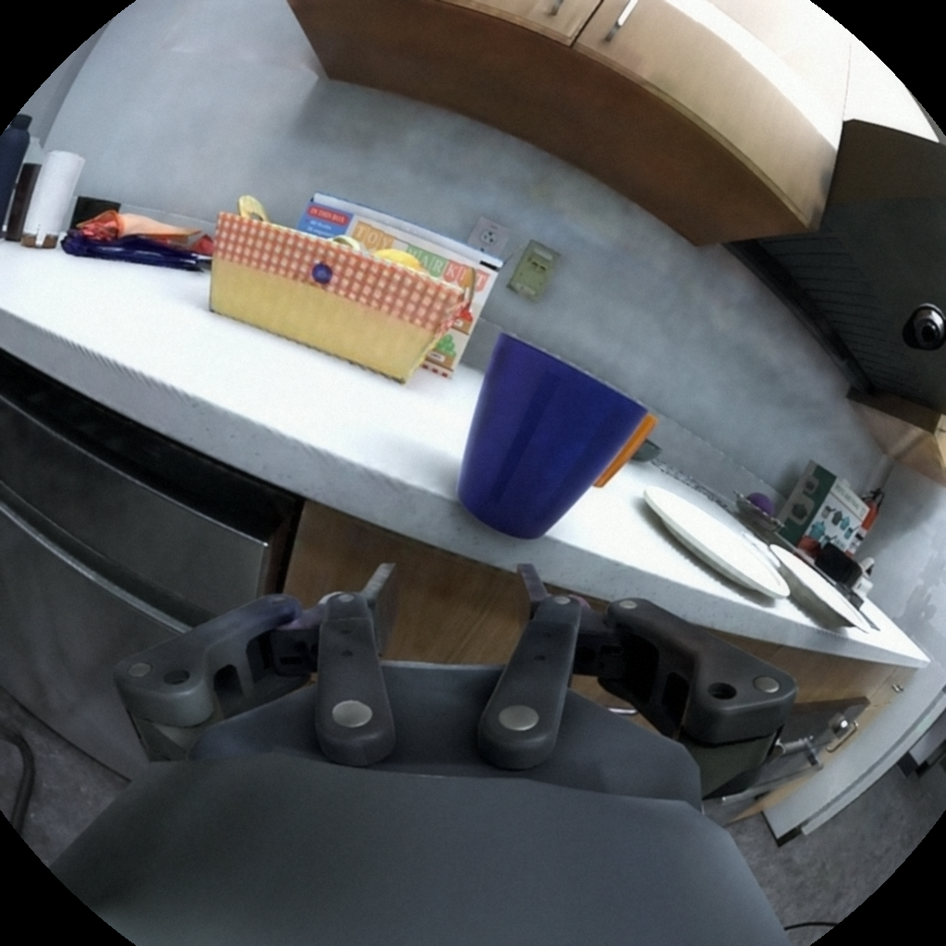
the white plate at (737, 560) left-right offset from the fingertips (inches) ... right by 11
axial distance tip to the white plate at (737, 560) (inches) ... 8
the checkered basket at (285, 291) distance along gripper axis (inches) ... 7
